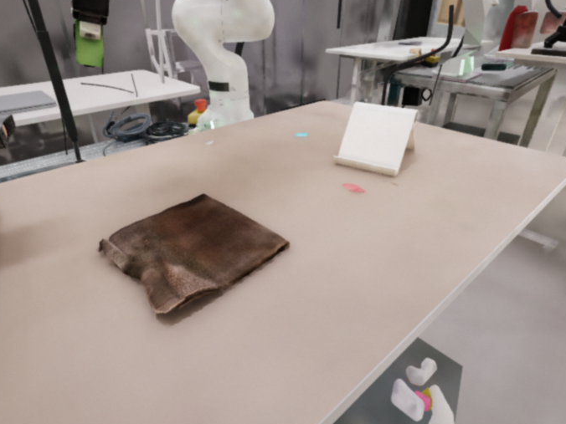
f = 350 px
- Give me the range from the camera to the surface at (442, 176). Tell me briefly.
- Its depth is about 581 mm.
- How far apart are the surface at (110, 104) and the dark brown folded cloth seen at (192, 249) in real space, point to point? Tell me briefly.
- I get 972 mm.
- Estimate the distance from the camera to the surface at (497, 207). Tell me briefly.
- It's roughly 497 mm from the lens.
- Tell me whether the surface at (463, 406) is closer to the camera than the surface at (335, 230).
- no
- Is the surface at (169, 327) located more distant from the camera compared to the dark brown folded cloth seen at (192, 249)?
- no
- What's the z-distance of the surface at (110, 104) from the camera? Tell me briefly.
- Close to 1149 mm.
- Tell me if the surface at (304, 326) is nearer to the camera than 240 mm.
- no
